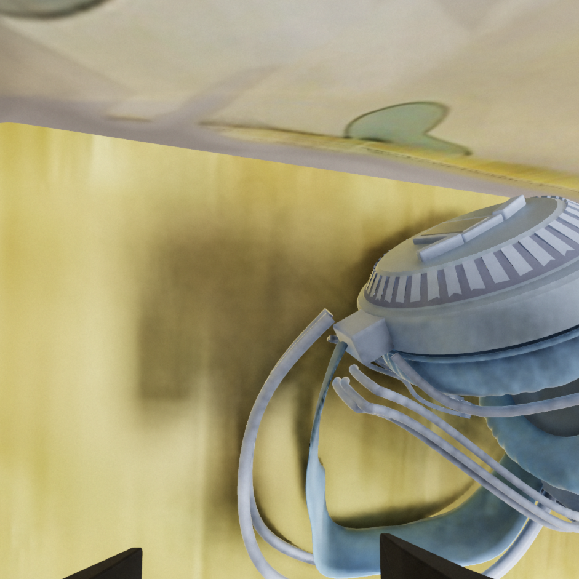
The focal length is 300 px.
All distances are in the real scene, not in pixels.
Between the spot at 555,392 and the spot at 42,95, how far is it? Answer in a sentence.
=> The actual distance between the spot at 42,95 and the spot at 555,392 is close to 291 mm.
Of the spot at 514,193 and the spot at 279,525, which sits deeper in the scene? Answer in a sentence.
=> Of the two, the spot at 514,193 and the spot at 279,525, the farther is the spot at 514,193.
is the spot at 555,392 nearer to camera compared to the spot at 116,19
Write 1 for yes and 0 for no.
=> 0
